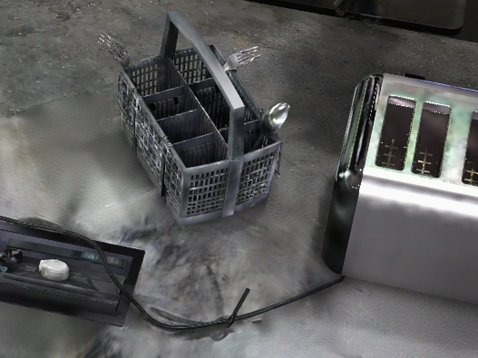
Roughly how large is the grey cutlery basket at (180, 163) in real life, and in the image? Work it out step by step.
Actual size ~ 25.8 cm
Opposite edges: (153, 56), (246, 208)
Apparent size = sqrt((246 - 153)**2 + (208 - 56)**2) = 178 px
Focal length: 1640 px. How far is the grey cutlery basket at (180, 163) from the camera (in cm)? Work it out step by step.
Distance = focal length * actual size / apparent size = 1640 * 25.8 / 178 = 237.7 cm
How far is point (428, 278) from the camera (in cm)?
219.0
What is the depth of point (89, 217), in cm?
229.3
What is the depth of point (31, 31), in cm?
254.6
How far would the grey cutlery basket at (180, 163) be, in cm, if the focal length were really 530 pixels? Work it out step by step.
Distance = focal length * actual size / apparent size = 530 * 25.8 / 178 = 76.8 cm
